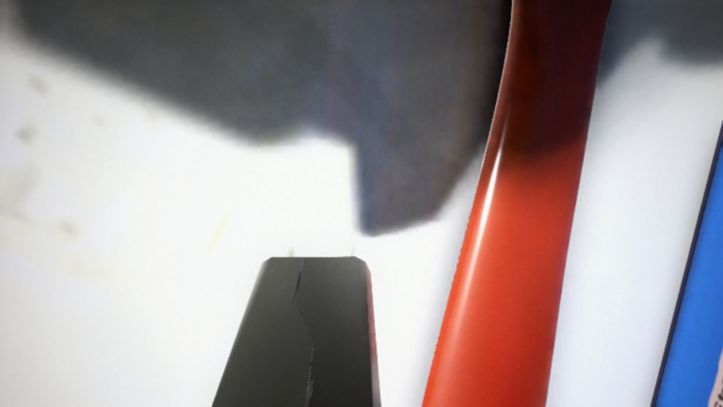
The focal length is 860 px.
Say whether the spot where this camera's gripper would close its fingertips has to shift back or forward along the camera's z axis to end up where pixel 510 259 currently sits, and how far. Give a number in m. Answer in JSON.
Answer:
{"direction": "forward", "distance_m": 0.025}

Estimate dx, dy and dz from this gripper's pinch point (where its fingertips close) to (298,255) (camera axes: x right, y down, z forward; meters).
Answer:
(-0.004, -0.008, 0.027)

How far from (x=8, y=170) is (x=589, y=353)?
0.291 ft

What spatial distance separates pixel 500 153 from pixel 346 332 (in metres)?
0.047

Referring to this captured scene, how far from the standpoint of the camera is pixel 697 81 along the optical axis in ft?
0.401

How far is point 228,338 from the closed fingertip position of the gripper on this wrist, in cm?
3.2

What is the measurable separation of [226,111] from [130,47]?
0.014 meters

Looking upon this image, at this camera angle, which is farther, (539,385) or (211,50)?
(539,385)

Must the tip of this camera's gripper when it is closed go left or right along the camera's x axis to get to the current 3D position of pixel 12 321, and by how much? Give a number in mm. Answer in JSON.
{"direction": "left", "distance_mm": 39}

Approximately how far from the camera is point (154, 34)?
0.329 ft

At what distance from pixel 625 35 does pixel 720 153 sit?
0.082ft

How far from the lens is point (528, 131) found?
106mm

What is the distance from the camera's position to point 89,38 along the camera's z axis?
0.323ft

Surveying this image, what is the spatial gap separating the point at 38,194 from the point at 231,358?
0.051 metres

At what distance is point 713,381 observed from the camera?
0.417ft

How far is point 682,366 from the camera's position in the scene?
0.134 meters

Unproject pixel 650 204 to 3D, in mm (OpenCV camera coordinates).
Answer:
(43, 0, 128)

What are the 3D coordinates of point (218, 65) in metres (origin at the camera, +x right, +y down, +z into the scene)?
(-0.017, -0.017, 0.104)

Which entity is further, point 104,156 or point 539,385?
point 539,385

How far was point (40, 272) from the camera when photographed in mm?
107

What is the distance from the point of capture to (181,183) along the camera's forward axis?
10.8cm

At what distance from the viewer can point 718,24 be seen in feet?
0.393

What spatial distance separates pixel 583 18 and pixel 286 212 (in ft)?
0.145

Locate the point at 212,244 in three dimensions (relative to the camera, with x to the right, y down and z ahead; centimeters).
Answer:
(-1.9, 0.5, 11.2)
